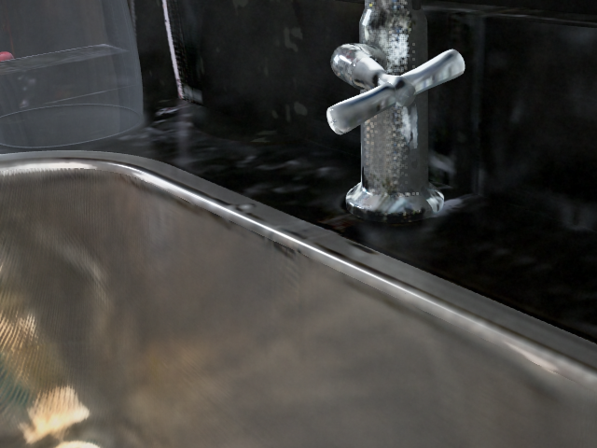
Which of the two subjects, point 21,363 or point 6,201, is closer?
point 6,201

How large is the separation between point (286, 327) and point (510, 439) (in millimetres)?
117

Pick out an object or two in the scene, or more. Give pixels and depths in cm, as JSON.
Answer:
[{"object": "silver tap handle", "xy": [433, 74], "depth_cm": 29.9}]

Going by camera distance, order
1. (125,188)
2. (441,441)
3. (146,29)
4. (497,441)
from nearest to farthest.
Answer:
1. (497,441)
2. (441,441)
3. (125,188)
4. (146,29)

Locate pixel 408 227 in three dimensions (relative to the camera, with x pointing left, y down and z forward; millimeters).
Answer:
(-46, 1, 344)

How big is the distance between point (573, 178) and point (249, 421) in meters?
0.190

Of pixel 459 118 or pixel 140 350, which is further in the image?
pixel 140 350

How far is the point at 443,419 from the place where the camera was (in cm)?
28.9

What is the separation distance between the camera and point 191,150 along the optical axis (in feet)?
1.500

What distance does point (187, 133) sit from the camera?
491mm

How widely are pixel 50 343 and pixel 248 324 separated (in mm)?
169

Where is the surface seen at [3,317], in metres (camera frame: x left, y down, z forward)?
(0.172, 0.055, 0.475)

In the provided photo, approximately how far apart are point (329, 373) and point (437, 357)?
0.065 metres

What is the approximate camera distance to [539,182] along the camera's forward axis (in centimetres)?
34.7

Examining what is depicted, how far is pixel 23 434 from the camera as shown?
19.69 inches

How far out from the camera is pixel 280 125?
0.482 m

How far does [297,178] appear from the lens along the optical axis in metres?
0.407

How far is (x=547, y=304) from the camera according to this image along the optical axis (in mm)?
278
